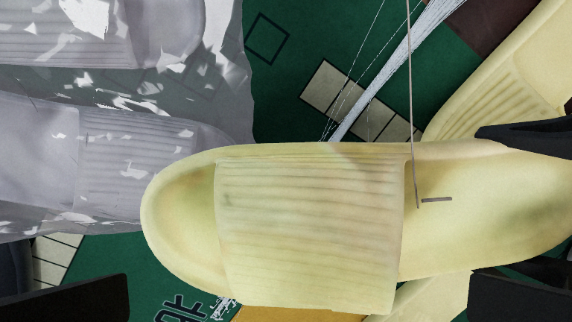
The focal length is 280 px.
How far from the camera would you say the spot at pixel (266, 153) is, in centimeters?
Approx. 13.9cm.
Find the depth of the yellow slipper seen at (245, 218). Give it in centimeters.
Approx. 12.0cm.
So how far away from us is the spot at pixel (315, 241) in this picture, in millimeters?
Approx. 114mm.
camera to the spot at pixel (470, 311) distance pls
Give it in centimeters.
Approx. 8.1cm.
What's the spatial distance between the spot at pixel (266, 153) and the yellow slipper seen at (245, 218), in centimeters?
Approx. 3.5cm.
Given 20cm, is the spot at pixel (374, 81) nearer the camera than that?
No.
